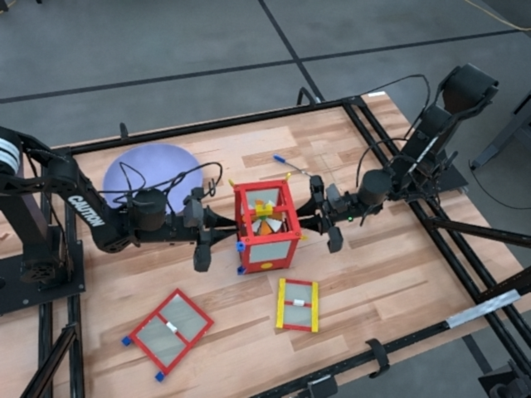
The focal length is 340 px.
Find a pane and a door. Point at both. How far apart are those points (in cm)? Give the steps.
Pane: at (290, 313), depth ≈ 74.8 cm
Door: at (164, 337), depth ≈ 69.9 cm
Gap across the image ≈ 26.7 cm
Depth gap = 74.8 − 69.9 = 4.9 cm
Total distance = √(gap across the image² + depth gap²) = √(26.7² + 4.9²) = 27.1 cm
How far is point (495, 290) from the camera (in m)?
0.739
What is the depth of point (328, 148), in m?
1.047
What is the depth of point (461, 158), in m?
2.116
